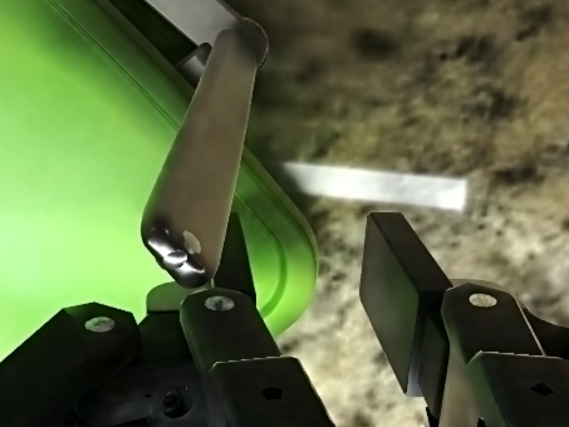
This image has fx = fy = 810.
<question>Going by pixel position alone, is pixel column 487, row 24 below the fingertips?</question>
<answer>no</answer>
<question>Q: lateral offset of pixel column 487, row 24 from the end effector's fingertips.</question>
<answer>right: 0.04 m</answer>
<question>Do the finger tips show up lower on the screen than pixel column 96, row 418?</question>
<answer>no</answer>
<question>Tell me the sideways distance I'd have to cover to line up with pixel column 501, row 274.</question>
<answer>right: 0.05 m</answer>
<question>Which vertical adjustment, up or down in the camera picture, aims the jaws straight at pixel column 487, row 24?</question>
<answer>up</answer>
